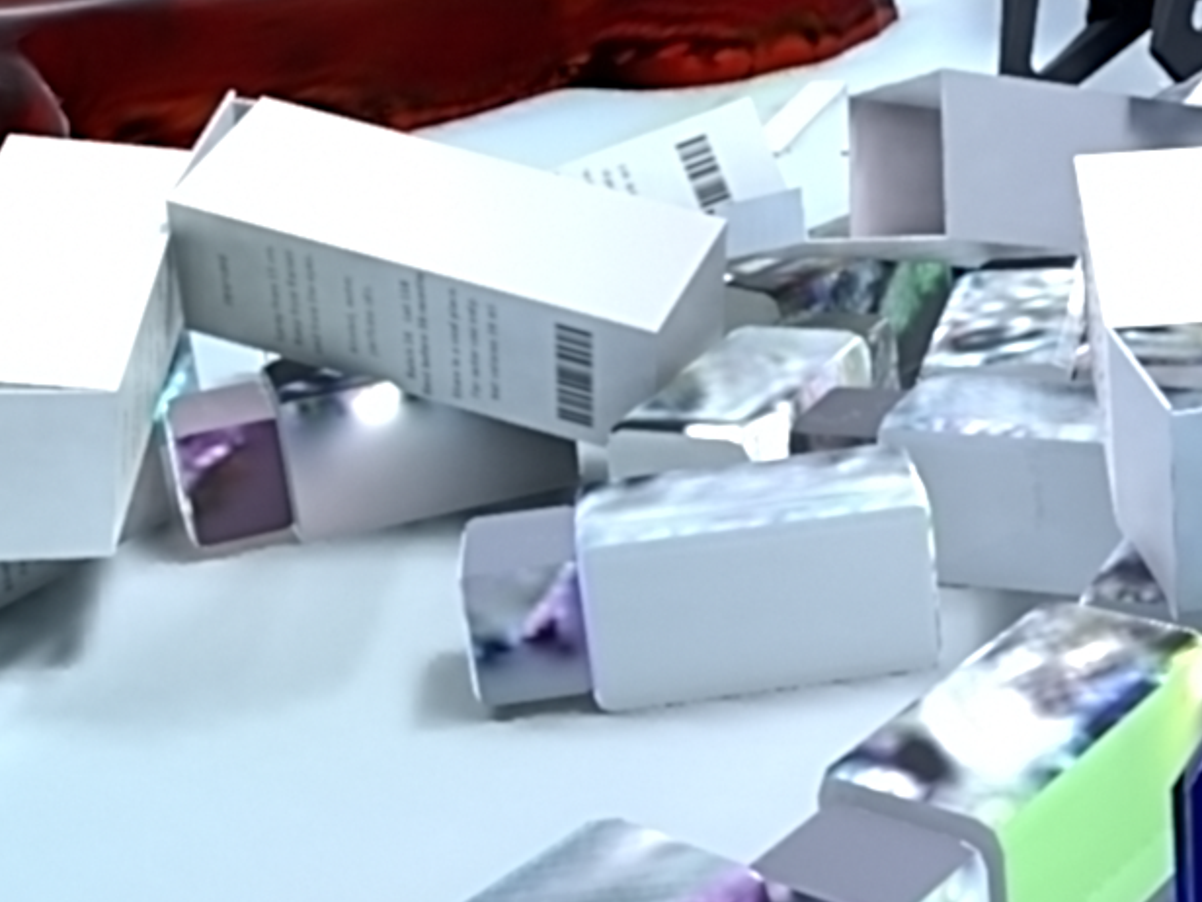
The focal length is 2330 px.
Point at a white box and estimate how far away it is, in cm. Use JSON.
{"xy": [393, 241], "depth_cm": 54.7}
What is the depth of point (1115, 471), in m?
0.45
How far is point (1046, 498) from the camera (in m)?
0.51
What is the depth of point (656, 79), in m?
1.01
